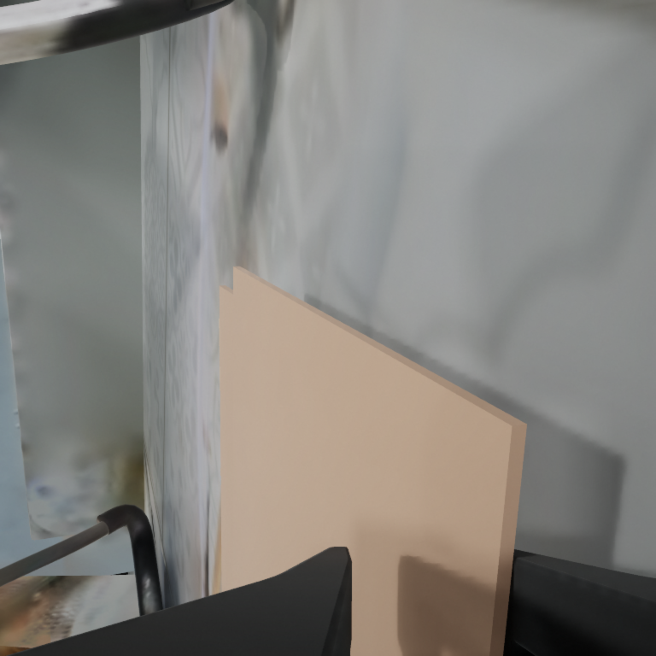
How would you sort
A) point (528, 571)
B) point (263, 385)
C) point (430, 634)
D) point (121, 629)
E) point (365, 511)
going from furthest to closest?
point (263, 385) → point (365, 511) → point (430, 634) → point (528, 571) → point (121, 629)

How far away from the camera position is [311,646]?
3.8 centimetres

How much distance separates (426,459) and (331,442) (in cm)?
3.8

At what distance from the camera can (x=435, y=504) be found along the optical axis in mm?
97

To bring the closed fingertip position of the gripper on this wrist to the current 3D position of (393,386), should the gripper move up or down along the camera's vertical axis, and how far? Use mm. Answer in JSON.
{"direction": "up", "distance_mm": 28}

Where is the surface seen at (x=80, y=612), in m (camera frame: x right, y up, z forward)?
(-0.251, -0.288, 0.725)

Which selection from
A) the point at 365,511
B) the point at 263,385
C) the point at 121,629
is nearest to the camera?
the point at 121,629

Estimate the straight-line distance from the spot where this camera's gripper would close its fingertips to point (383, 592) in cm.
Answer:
1.5

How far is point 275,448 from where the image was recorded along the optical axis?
0.559 ft

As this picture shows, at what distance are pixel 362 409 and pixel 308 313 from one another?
0.030 metres

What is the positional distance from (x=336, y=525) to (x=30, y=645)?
2.215 feet

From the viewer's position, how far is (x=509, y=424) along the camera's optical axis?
8.0 cm

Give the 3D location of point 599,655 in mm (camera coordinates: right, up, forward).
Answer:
(23, -28, 61)

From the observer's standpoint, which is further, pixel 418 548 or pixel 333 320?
pixel 333 320

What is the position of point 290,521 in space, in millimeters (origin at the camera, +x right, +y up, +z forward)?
(-8, -44, 162)

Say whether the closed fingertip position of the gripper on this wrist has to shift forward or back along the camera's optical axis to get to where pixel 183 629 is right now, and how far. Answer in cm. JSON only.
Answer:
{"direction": "back", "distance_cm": 5.8}

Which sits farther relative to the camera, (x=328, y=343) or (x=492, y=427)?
(x=328, y=343)

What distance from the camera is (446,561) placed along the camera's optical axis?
9.5 cm

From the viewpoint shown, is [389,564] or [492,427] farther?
[389,564]

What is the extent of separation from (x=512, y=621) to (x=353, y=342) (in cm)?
5.2

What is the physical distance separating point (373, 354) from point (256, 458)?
85 millimetres

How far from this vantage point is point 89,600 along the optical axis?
0.739 meters

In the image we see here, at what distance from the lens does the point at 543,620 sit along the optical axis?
0.074 m

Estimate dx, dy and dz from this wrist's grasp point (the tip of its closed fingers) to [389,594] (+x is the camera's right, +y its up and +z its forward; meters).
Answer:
(-0.003, -0.005, 0.012)

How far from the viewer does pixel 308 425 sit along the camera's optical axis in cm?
14.6

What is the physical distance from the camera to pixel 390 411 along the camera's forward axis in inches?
4.27
